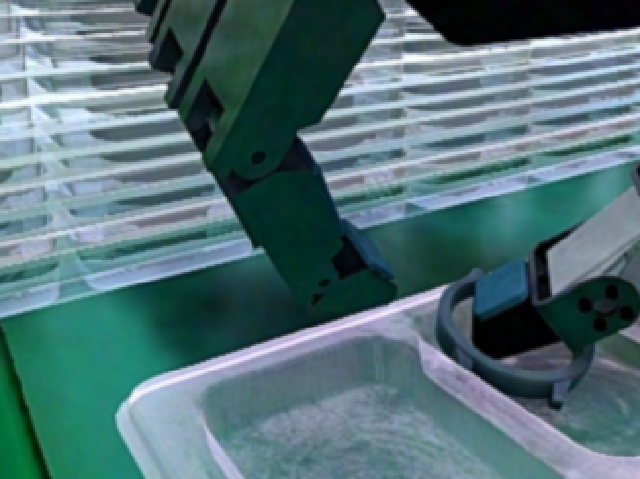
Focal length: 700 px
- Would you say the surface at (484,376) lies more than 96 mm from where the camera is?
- yes
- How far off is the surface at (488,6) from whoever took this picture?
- Approximately 157 mm.
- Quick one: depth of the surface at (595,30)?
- Roughly 176 mm.
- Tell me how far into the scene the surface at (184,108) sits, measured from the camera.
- Looks like 178 mm.
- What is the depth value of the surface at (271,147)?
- Roughly 168 mm from the viewpoint.
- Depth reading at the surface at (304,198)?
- I'd estimate 185 mm.
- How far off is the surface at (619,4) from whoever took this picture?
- Looks like 173 mm.
